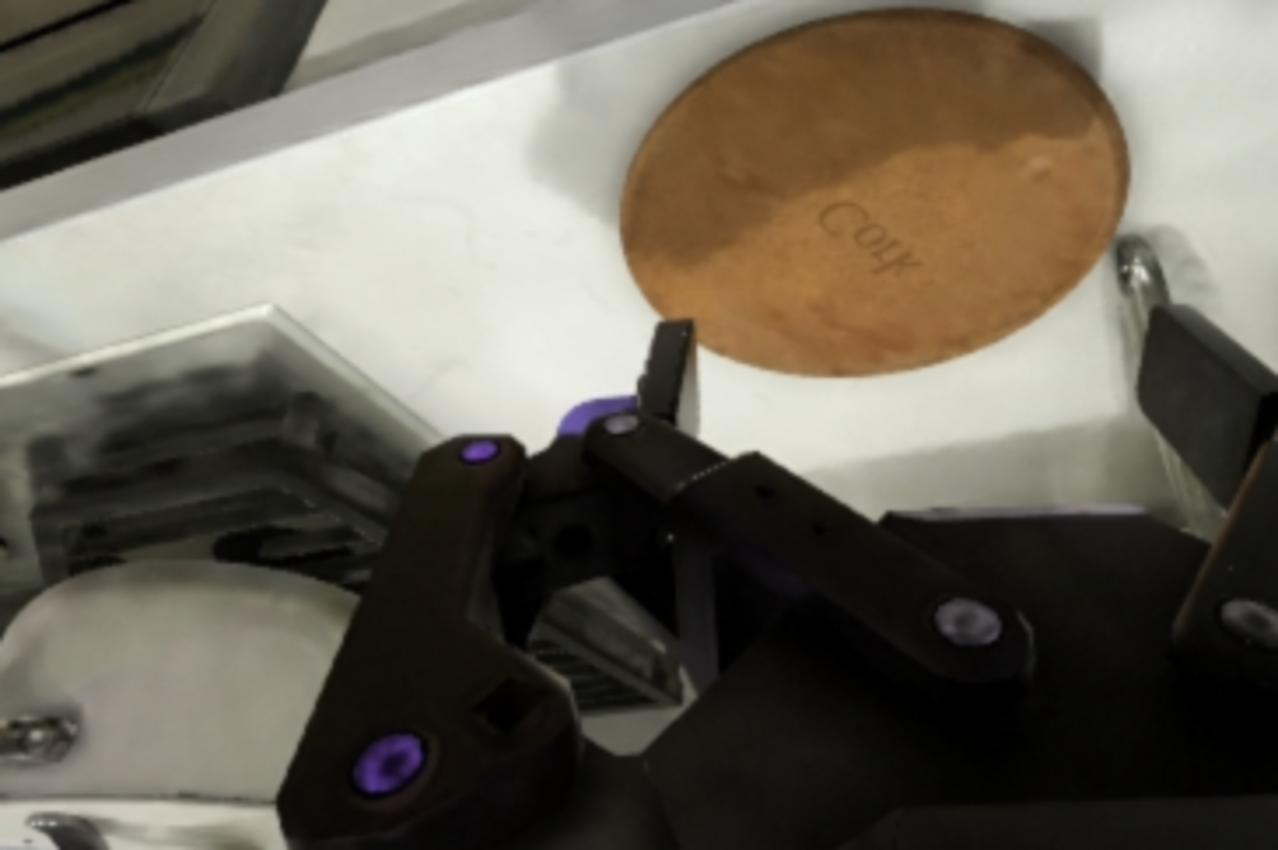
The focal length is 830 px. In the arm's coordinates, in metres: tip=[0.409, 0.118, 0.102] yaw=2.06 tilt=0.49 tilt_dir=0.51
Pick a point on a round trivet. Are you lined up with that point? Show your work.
Round trivet: at (849, 257)
Spot straight below the gripper: (853, 31)
Gap right in the image: about 0.005 m
Gap up in the image: about -0.097 m
Image right, in the arm's axes = (cos(yaw), sin(yaw)) = (cos(2.06), sin(2.06)) = (-0.470, 0.883)
Image up, in the arm's axes = (-sin(yaw), cos(yaw)) = (-0.883, -0.470)
Move = gap right * image right + gap up * image up = 0.005 * (-0.470, 0.883) + (-0.097) * (-0.883, -0.470) = (0.083, 0.050) m
Target = tip + move = (0.409, 0.118) + (0.083, 0.050) = (0.492, 0.168) m
Distance to move = sqrt(0.083^2 + 0.050^2) = 0.097 m
Lined up (within 0.02 m)? 0.097 >= 0.02, so no
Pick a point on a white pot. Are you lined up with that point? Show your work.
White pot: at (82, 711)
Spot straight below the gripper: (853, 31)
Gap right in the image: about -0.331 m
Gap up in the image: about -0.241 m
Image right, in the arm's axes = (cos(yaw), sin(yaw)) = (cos(2.06), sin(2.06)) = (-0.470, 0.883)
Image up, in the arm's axes = (-sin(yaw), cos(yaw)) = (-0.883, -0.470)
Move = gap right * image right + gap up * image up = -0.331 * (-0.470, 0.883) + (-0.241) * (-0.883, -0.470) = (0.368, -0.179) m
Target = tip + move = (0.409, 0.118) + (0.368, -0.179) = (0.777, -0.061) m
Distance to move = sqrt(0.368^2 + (-0.179)^2) = 0.409 m
Lined up (within 0.02 m)? 0.409 >= 0.02, so no
